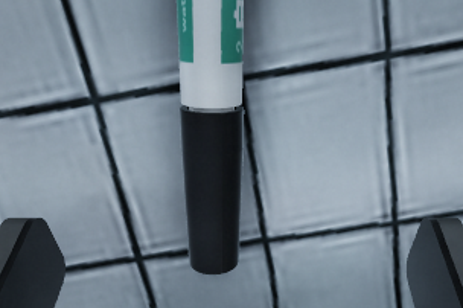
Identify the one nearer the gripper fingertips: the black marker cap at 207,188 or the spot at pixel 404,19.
The black marker cap at 207,188
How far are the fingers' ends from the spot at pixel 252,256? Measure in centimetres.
Around 2.7 cm
